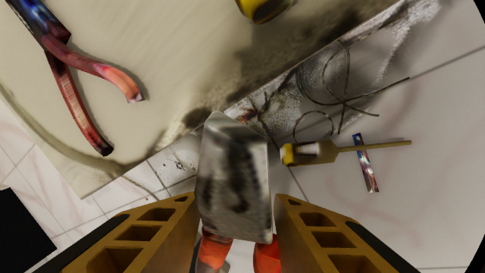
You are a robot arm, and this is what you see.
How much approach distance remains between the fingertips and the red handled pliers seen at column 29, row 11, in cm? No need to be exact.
8 cm
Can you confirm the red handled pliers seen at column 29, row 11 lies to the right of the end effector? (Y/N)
N
